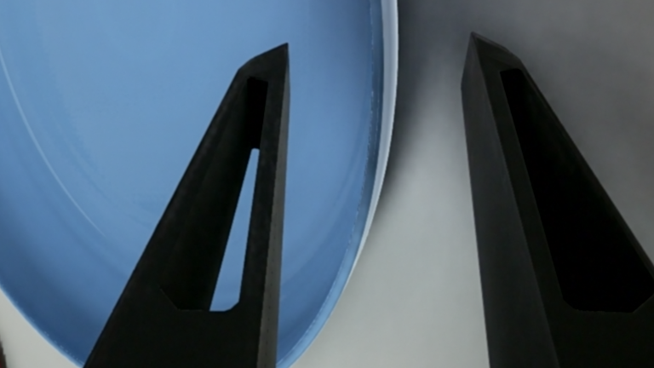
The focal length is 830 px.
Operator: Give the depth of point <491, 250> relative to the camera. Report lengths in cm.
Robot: Close to 10.2 cm.
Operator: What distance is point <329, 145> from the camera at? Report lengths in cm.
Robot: That's 17.2 cm.
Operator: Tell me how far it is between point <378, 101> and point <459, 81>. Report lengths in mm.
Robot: It comes to 30 mm.
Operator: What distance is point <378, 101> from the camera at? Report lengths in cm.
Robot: Around 12.6 cm.
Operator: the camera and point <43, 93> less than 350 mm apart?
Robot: Yes
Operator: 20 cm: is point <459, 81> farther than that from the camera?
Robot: No
